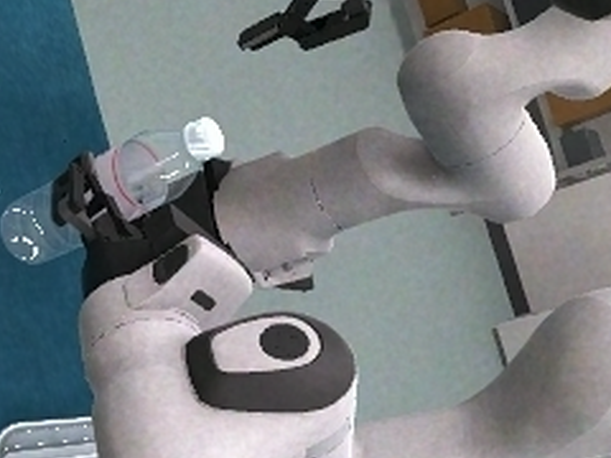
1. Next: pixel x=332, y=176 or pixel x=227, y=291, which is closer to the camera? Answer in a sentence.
Pixel x=227, y=291 is closer.
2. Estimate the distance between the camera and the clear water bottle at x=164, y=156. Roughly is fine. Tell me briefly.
Around 71 cm.
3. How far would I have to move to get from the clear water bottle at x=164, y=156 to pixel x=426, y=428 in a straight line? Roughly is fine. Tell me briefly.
Straight line: 29 cm.
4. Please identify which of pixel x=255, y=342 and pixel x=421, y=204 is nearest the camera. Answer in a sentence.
It looks like pixel x=255, y=342 is nearer.
